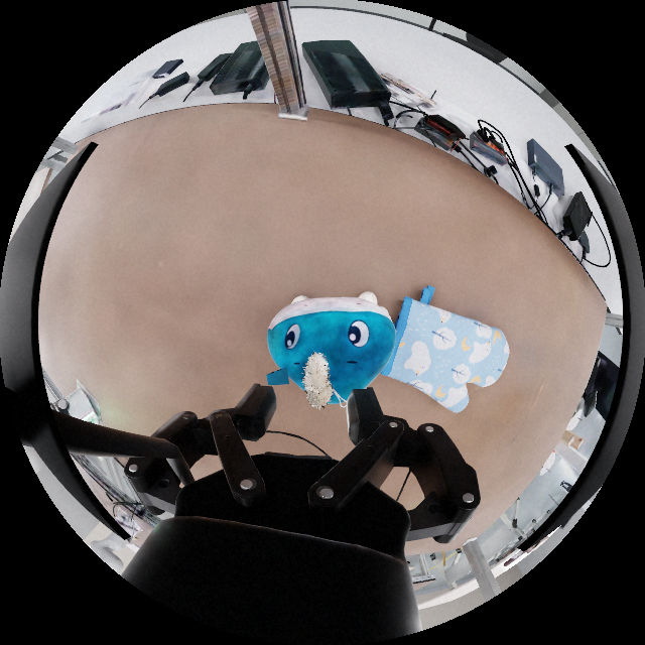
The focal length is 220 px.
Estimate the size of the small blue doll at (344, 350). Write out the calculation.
Real size ≈ 12.5 cm
Opposite edges: (271, 355), (395, 347)
Size in the image = √((395 - 271)² + (355 - 347)²) = 124 px
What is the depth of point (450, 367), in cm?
33.8
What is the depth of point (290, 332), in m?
0.205
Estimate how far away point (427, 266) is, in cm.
35.3
